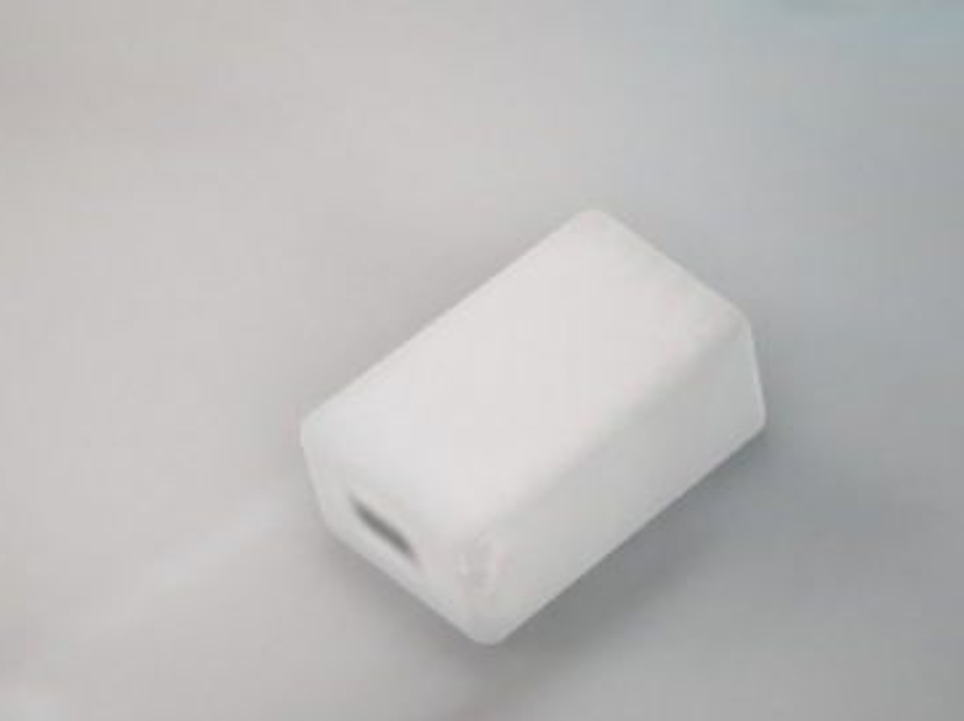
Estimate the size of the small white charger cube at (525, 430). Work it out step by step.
Actual size ≈ 5.8 cm
Endpoints: (366, 558), (705, 287)
Apparent size = √((705 - 366)² + (558 - 287)²) = 434 px
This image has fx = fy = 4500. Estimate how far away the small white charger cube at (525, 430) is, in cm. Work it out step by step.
Depth = focal length × actual size / apparent size = 4500 × 5.8 / 434 = 60.1 cm
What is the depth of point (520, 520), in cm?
58.4
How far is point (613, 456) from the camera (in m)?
0.59
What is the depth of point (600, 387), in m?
0.59
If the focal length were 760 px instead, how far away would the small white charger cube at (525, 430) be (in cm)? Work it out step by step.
Depth = focal length × actual size / apparent size = 760 × 5.8 / 434 = 10.2 cm
